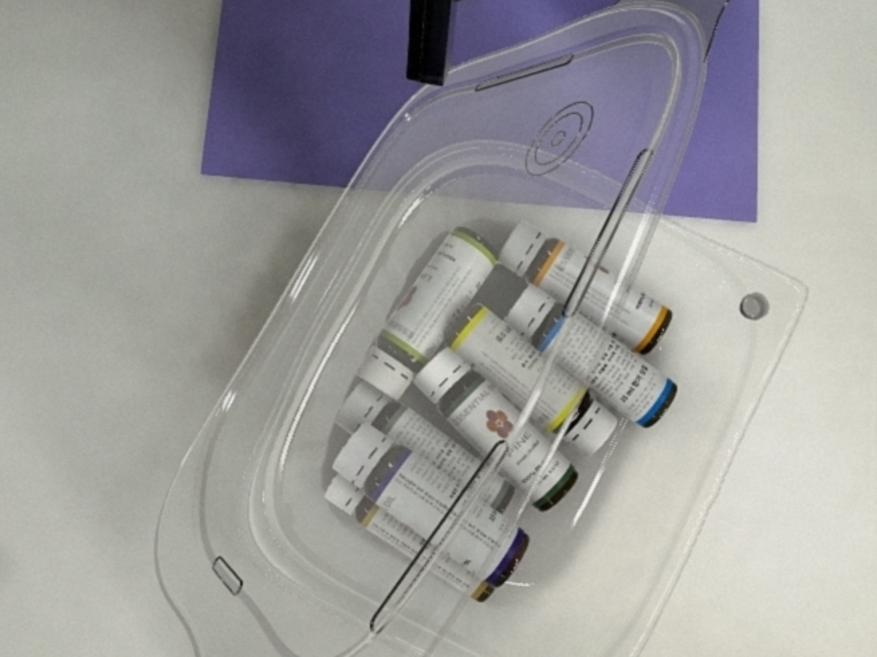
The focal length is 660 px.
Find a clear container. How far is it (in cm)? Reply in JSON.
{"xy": [330, 546], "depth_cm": 12.8}
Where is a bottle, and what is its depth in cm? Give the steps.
Position in the image: (616, 365)
Endpoints: (615, 407), (647, 362)
Size in the image = √((647 - 615)² + (407 - 362)²) = 55 px
True size ≈ 2.4 cm
Distance = focal length × true size / size in the image = 660 × 2.4 / 55 = 28.8 cm
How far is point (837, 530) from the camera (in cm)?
29.9
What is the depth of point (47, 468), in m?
0.273
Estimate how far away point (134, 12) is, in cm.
30.3
